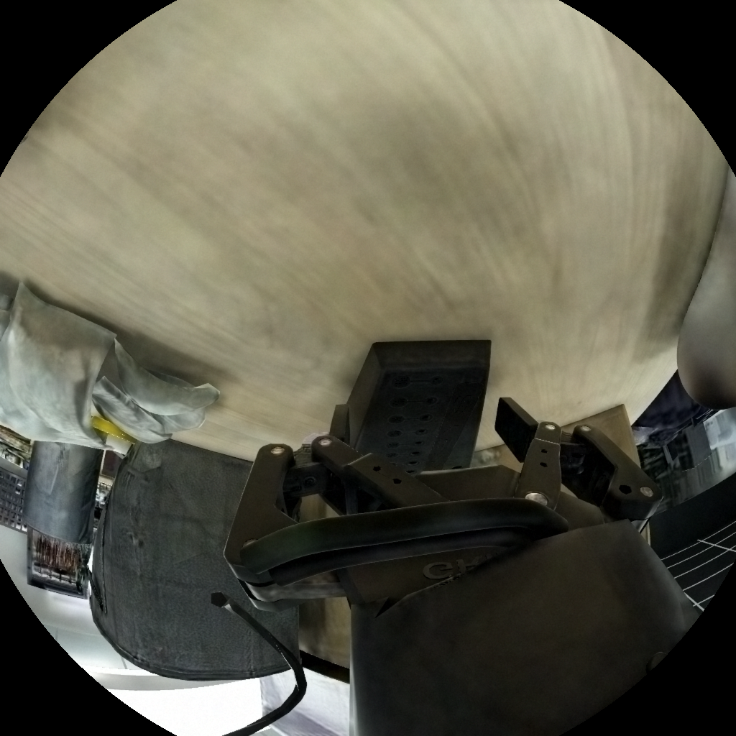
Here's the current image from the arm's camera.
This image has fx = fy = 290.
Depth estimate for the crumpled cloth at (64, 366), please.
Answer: Roughly 0.077 m.
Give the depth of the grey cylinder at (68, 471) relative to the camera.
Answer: I'd say 0.171 m.
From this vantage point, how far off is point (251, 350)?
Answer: I'd estimate 0.129 m.
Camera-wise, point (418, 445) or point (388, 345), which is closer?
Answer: The nearer one is point (388, 345).
